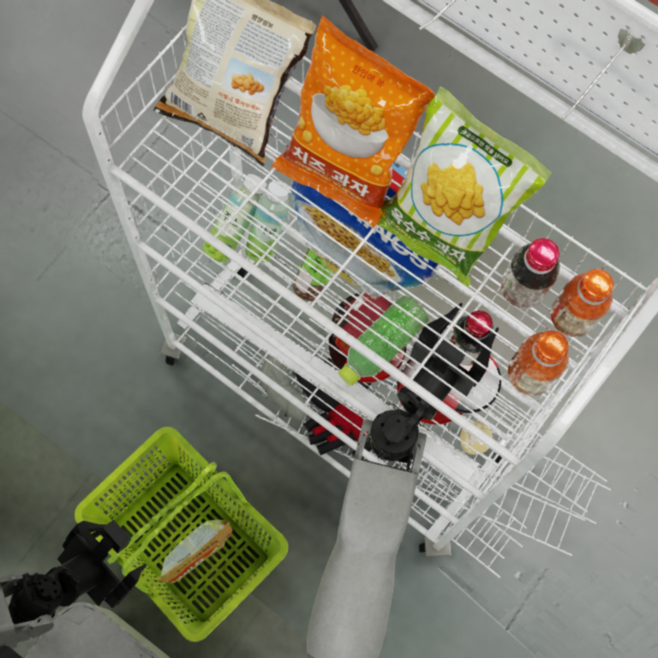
1. Need the closer of the lime green basket @ [278, 547] and the snack rack @ [600, 367] to the camera. Tell me briefly.
Should be the snack rack.
2. is the orange snack bag @ [356, 156] behind point [167, 564] depth-wise
(Y/N)
N
3. Looking at this photo, what's the depth of the orange bottle @ [580, 300]? Answer in a sentence.
The orange bottle @ [580, 300] sits about 1.33 metres away.
4. Work out which of the green chips bag @ [455, 182] and point [126, 334] is closer to the camera. Tell me briefly.
Going with the green chips bag @ [455, 182].
5. depth from camera for point [634, 557]
Tell me briefly.
Maybe 2.24 metres.
